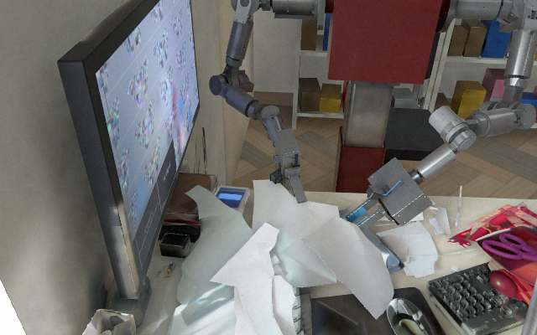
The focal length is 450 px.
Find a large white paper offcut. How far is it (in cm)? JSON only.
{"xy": [311, 217], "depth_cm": 102.2}
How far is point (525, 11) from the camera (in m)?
1.10
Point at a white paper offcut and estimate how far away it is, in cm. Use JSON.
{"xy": [272, 312], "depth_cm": 82.7}
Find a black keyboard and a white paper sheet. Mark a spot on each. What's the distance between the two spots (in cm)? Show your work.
Black keyboard: pixel (484, 315), depth ≈ 86.6 cm
White paper sheet: pixel (354, 272), depth ≈ 92.5 cm
Difference in the image plane ≈ 25.0 cm
Depth difference = 92.5 - 86.6 = 5.9 cm
Straight-line distance = √(difference in the image plane² + depth difference²) = √(25.0² + 5.9²) = 25.7 cm
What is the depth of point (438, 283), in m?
0.93
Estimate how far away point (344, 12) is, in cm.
114.0
